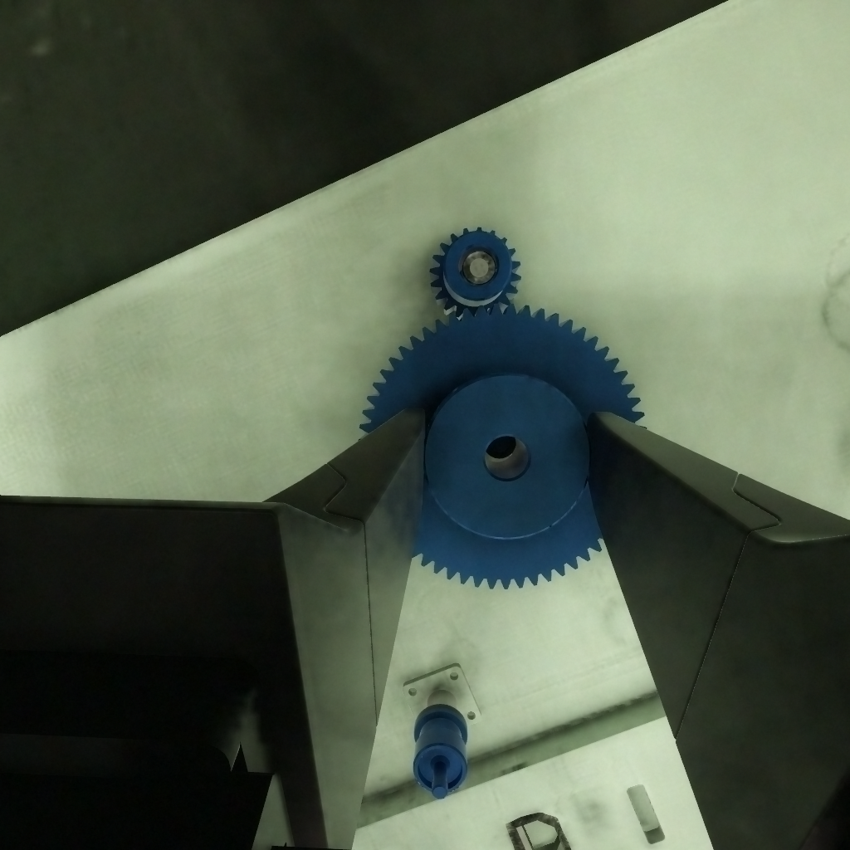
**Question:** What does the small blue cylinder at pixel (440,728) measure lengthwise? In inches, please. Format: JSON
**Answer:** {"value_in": 0.9}

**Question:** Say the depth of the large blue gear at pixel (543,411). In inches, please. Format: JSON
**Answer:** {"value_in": 4.1}

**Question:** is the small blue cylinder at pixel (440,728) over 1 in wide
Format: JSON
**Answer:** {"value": false}

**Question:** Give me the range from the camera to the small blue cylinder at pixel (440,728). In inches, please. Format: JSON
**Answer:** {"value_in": 5.1}

